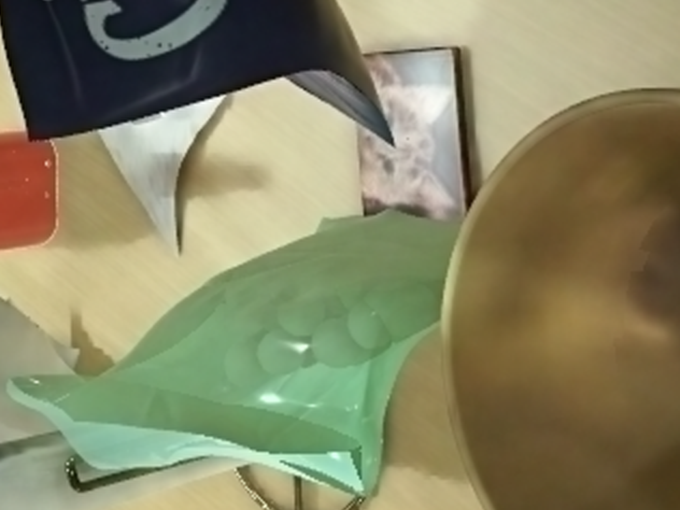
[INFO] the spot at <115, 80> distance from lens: 0.97 m
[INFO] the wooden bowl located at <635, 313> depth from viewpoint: 1.26 m
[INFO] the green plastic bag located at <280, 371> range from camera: 1.21 m
